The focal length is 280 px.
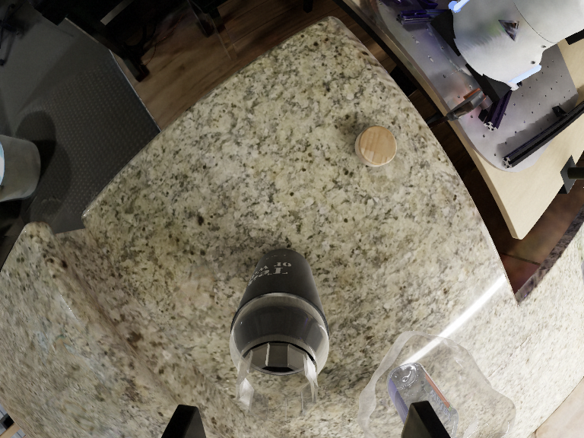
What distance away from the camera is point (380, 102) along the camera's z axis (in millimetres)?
333

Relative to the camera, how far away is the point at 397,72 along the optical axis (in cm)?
49.2

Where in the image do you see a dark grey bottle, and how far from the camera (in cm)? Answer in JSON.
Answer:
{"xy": [289, 324], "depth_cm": 15.4}

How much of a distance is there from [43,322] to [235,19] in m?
1.509

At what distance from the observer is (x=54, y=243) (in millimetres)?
248

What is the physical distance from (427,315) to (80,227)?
1.663 m

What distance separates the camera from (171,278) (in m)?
0.348

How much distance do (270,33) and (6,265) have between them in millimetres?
1416

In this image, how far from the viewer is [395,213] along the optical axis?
13.59 inches

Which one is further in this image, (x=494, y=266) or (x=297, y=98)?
(x=494, y=266)

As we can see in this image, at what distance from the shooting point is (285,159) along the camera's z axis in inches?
13.28

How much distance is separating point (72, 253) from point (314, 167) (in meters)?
0.336

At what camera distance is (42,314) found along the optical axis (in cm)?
23.2

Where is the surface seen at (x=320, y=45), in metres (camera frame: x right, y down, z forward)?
(0.039, -0.236, 0.325)

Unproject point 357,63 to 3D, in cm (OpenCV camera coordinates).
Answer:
(8.8, -21.0, 32.7)

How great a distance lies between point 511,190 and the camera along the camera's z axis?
0.397m

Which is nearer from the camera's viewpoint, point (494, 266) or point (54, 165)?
point (494, 266)
